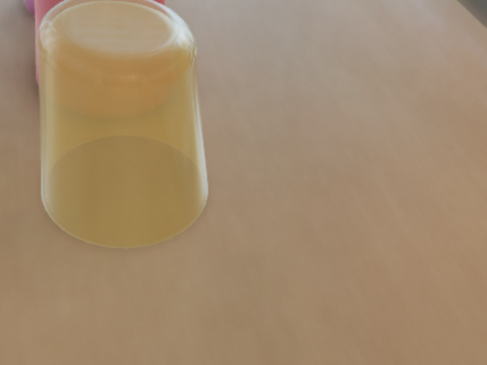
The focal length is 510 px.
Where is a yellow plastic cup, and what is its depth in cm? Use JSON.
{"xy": [145, 196], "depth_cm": 20.3}
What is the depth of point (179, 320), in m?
0.20
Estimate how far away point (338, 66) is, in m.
0.35
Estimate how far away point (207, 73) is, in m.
0.32
